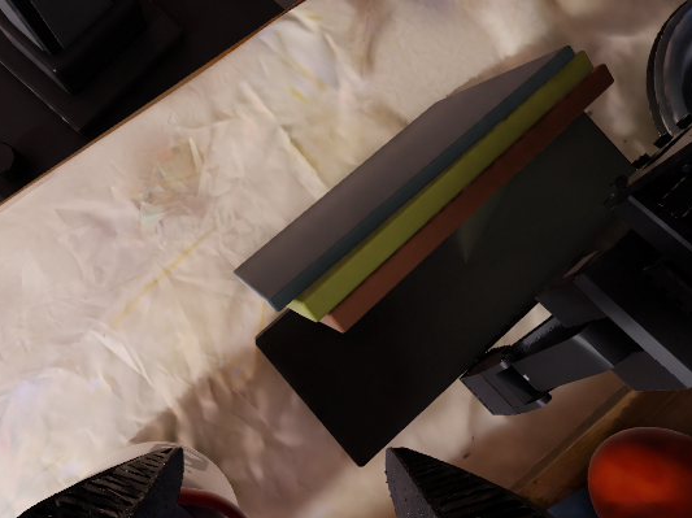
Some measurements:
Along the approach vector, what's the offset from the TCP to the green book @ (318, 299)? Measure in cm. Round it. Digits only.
7

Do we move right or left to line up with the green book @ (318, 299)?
right

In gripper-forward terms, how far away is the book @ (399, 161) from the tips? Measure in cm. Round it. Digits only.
14

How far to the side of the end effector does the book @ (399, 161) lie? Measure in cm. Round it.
right 7

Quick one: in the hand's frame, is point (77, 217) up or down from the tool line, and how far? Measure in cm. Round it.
up 6

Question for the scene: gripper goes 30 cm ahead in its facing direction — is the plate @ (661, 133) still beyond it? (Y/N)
N

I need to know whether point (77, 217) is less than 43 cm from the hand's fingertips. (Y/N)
Y

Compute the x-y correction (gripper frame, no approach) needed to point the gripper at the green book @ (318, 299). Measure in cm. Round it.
right 2, up 3

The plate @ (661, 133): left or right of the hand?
right

